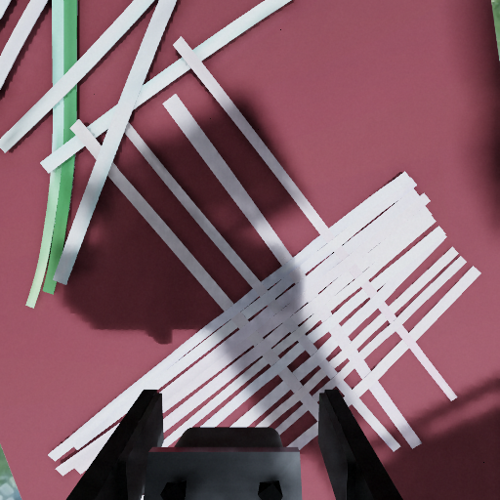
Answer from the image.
### With a tolerance of 50 mm, is the gripper pointed at pixel x=358, y=274?
no

### Fingertips: closer than 200 mm to the white strip near x=13, y=44?
no

### does pixel x=135, y=67 fall within 290 mm of gripper tips
yes

